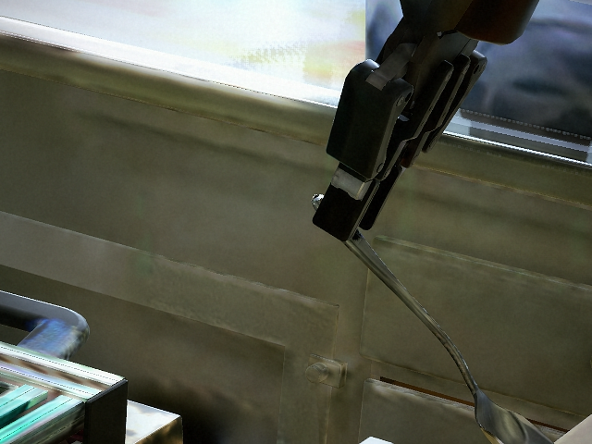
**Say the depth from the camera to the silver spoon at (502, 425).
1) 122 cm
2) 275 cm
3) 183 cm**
1

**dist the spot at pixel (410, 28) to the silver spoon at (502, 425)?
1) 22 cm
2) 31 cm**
1

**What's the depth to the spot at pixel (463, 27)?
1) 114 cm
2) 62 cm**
1

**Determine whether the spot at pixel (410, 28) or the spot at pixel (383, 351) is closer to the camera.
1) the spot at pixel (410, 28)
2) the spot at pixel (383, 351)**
1

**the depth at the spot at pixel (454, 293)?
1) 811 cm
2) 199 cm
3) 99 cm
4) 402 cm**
2

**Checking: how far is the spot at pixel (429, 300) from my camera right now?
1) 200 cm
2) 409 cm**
1

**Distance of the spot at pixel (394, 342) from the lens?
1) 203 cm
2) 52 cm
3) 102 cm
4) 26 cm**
1

